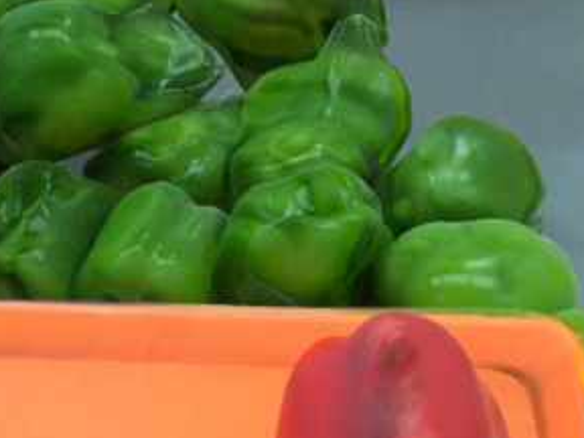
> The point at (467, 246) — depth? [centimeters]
50.0 cm.
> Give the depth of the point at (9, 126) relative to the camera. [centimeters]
59.7 cm.
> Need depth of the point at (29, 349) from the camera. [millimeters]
392 mm.
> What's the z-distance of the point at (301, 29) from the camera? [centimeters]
67.3 cm.
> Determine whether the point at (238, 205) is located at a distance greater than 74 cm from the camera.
No.
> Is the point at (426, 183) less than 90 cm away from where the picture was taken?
Yes.
